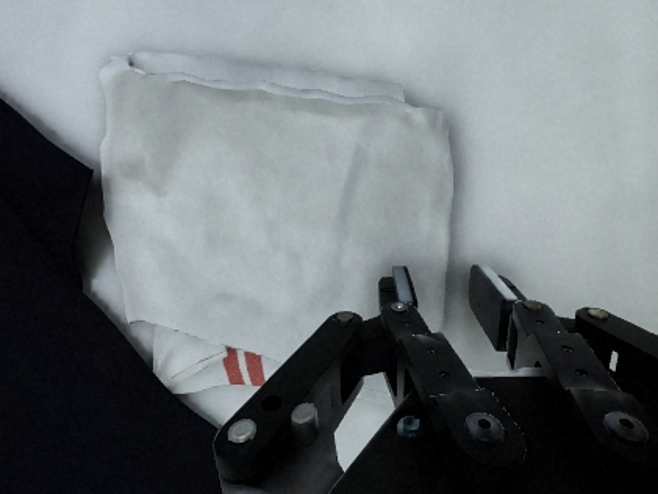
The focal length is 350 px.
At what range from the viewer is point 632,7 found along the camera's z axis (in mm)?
115

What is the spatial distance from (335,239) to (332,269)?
16mm

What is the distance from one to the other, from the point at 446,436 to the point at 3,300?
281mm

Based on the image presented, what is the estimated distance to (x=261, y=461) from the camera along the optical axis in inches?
2.87

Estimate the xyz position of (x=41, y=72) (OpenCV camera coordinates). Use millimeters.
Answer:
(-143, -89, 193)

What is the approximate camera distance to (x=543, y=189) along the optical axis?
14.4cm

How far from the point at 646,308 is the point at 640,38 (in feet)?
0.376

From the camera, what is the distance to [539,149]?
0.456ft

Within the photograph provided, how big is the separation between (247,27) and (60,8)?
95 millimetres

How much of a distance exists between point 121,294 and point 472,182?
0.696 feet

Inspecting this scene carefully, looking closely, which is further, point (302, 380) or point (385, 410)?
point (385, 410)

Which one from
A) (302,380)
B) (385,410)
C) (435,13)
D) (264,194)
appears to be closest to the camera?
(302,380)

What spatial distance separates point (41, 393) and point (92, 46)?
226 mm

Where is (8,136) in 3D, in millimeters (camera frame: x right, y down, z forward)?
(-162, -57, 198)

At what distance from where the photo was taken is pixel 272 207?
17.5 cm

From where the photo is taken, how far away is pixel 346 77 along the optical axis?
0.147 metres

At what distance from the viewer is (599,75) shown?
12.5cm

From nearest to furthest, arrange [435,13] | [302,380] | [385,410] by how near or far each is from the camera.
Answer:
1. [302,380]
2. [435,13]
3. [385,410]

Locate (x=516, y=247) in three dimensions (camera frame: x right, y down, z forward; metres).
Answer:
(0.088, 0.000, 0.155)

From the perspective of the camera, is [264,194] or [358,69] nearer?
[358,69]

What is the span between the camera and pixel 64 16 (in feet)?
0.586

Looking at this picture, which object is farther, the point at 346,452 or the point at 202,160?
the point at 346,452

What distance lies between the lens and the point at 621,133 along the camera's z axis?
0.423 ft
